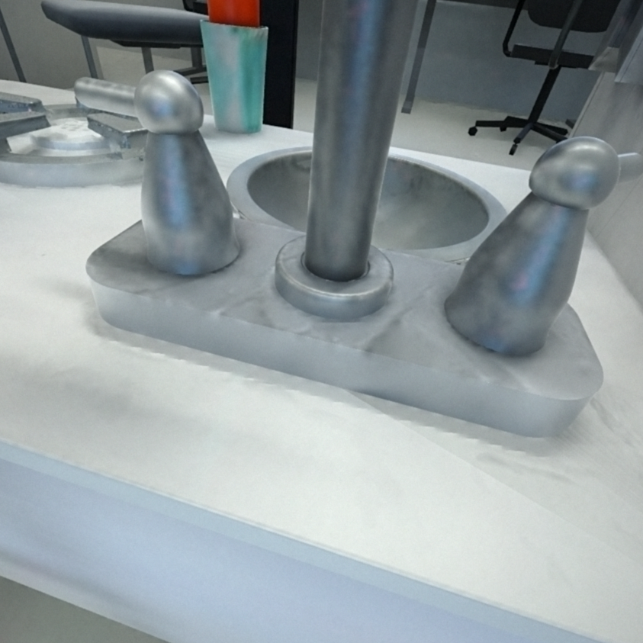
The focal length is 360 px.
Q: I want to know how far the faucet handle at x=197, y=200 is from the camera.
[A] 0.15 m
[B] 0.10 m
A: B
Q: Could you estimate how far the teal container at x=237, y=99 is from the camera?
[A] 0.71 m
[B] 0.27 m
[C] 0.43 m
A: B
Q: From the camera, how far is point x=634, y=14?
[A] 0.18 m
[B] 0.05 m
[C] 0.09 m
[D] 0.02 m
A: A
